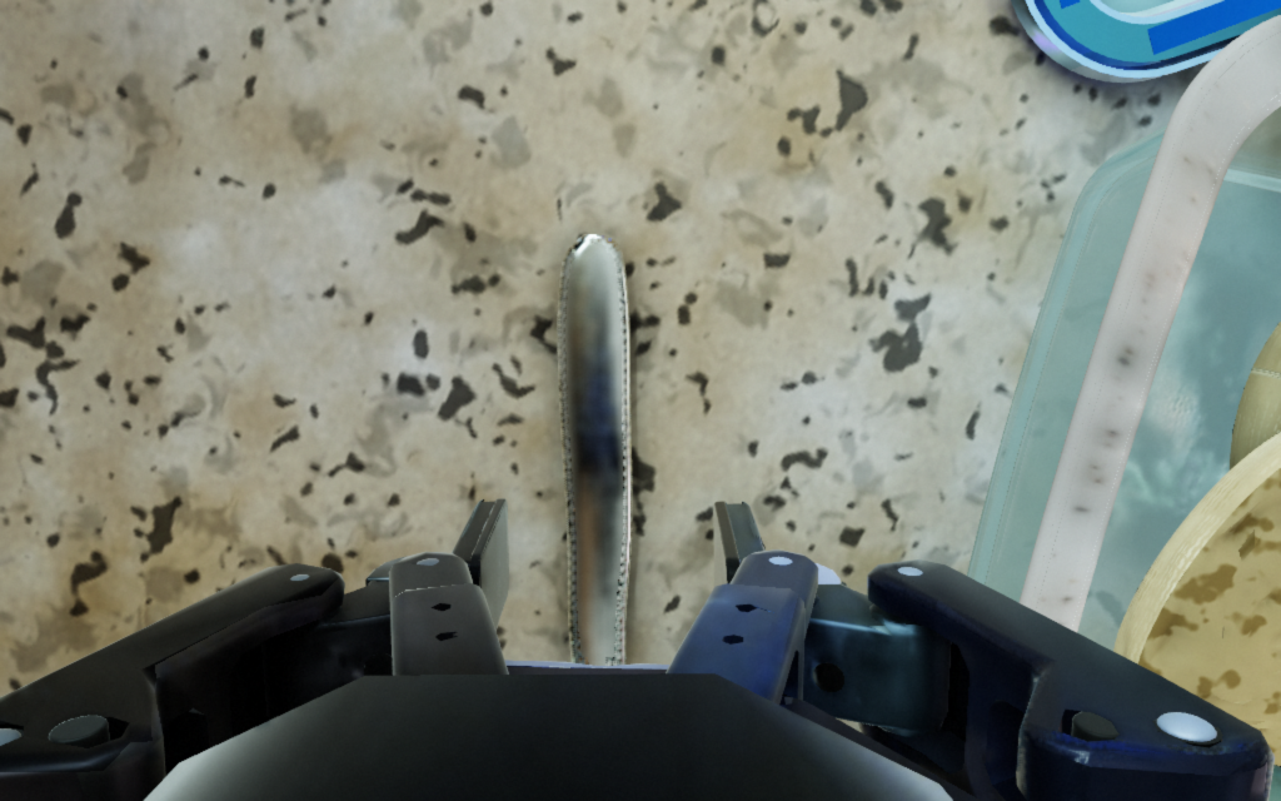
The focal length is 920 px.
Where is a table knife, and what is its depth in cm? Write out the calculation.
Location: (601, 439)
Endpoints: (561, 450), (631, 449)
Apparent span = sqrt((631 - 561)**2 + (450 - 449)**2) = 70 px
True span ~ 1.6 cm
Depth = focal length * true span / apparent span = 920 * 1.6 / 70 = 21.0 cm
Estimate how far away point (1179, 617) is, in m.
0.196
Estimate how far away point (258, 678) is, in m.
0.138
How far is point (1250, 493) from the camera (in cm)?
19.0
